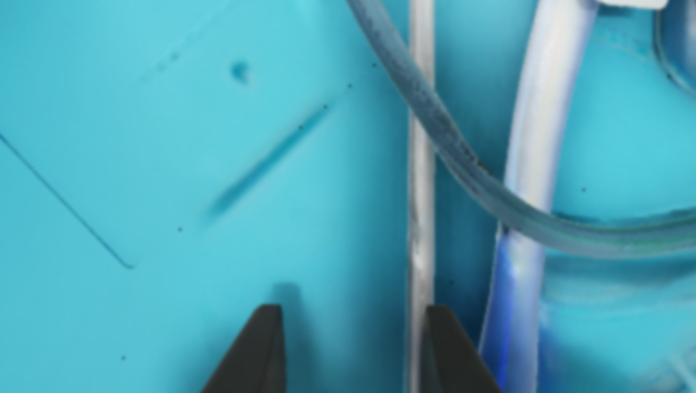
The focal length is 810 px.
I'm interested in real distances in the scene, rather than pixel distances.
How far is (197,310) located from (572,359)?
0.057 meters

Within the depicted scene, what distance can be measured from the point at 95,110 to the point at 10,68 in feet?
0.043

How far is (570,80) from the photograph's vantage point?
106mm

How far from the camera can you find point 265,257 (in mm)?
120

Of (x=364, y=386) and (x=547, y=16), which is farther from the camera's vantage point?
(x=364, y=386)

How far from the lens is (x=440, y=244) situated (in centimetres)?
11.9

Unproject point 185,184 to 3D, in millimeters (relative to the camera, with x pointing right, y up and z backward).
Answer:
(-24, 2, -118)

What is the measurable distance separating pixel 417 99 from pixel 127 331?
0.057 m

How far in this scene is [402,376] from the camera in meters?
0.124

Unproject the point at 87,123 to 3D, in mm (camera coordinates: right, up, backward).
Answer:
(-37, 10, -116)

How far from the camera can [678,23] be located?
10.6 centimetres

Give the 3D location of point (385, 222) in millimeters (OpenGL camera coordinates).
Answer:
(5, -4, -118)

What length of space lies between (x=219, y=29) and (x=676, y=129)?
0.219ft

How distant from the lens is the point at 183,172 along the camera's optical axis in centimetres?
11.8

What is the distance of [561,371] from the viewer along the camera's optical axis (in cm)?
12.3

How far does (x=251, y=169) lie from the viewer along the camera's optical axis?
117 mm

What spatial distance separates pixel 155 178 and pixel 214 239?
0.48 inches

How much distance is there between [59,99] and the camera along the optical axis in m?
0.115

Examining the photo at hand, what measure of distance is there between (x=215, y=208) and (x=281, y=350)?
0.075 feet
